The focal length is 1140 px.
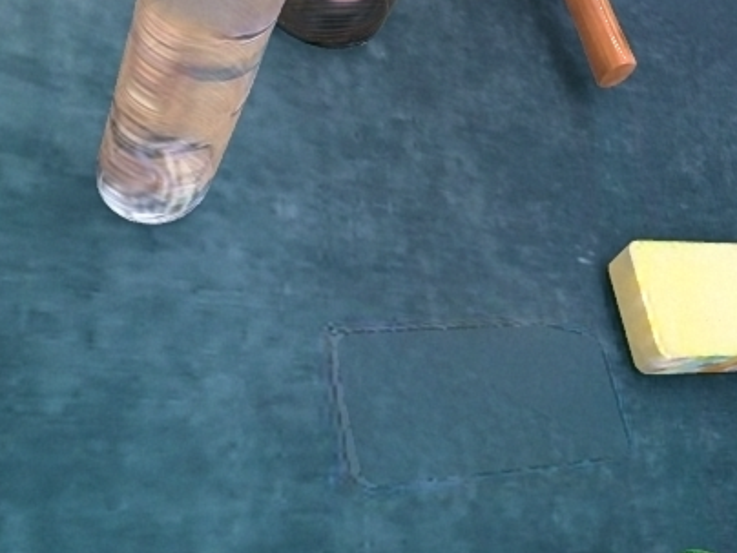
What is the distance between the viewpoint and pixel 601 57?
0.67 m

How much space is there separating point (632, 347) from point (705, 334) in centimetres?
4.0

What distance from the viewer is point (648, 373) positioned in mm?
609

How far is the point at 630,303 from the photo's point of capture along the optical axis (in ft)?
2.02

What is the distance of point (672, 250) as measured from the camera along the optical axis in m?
0.63

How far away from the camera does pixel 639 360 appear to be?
60.7 cm

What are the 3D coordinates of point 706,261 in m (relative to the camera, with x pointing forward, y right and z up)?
(0.630, 0.190, 0.008)

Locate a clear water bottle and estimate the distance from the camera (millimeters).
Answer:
(196,10), 423 millimeters

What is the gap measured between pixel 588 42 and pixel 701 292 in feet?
0.55

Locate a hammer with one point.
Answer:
(599,37)

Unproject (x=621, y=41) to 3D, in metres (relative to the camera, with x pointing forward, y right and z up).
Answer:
(0.664, 0.149, 0.139)

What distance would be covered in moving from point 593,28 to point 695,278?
0.16m

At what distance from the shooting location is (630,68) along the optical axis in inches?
26.25

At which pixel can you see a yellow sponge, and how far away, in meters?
(710, 322), 0.611 meters

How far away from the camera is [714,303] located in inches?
24.32

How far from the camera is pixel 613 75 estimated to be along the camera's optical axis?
67.0 centimetres
